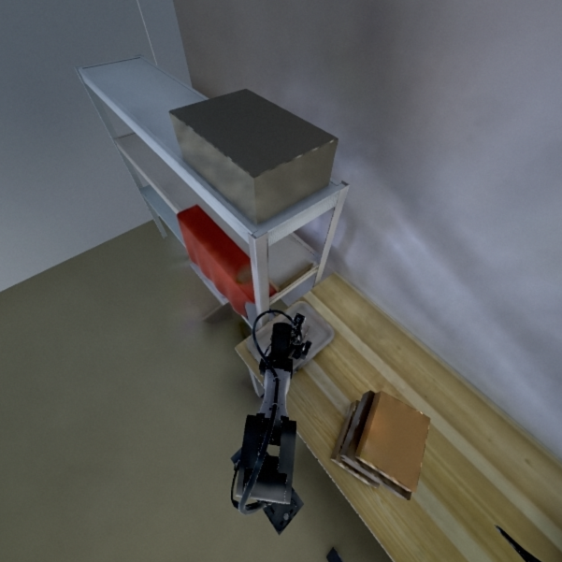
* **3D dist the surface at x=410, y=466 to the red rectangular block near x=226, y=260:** 82.8 centimeters
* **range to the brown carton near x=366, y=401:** 64.1 centimeters
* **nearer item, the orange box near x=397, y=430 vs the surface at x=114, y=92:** the orange box near x=397, y=430
